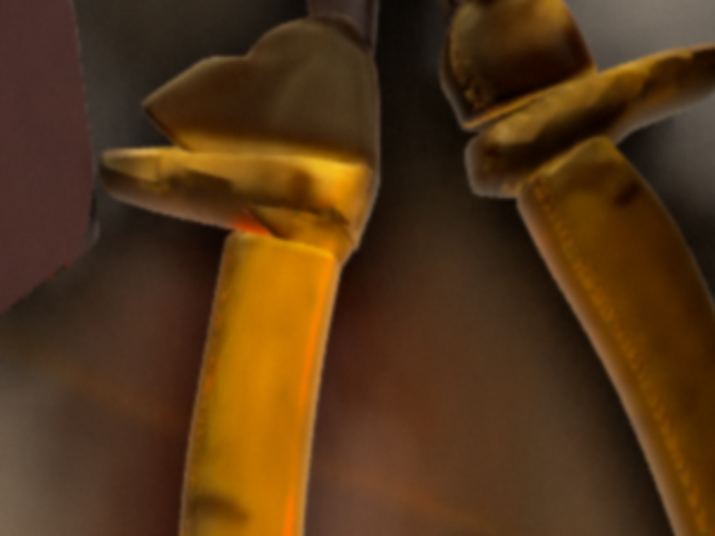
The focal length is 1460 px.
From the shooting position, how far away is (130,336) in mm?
160

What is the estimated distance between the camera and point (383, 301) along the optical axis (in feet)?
0.522

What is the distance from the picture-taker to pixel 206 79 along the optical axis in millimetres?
142

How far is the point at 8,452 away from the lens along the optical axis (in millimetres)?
159

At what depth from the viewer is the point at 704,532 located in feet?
0.452

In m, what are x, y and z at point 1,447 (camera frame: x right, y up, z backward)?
(-0.038, -0.019, -0.159)

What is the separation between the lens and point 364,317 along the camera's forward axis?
15.9cm

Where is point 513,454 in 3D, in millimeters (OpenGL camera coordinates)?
(17, -20, -157)

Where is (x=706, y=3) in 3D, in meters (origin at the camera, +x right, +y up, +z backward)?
(0.039, 0.029, -0.161)

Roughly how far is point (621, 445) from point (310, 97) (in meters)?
0.051

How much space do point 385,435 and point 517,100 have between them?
0.040 meters

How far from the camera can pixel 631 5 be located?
0.161m

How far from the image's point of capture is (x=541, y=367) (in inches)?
6.21

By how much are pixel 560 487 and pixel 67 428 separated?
0.176ft

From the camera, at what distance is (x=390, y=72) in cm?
16.2
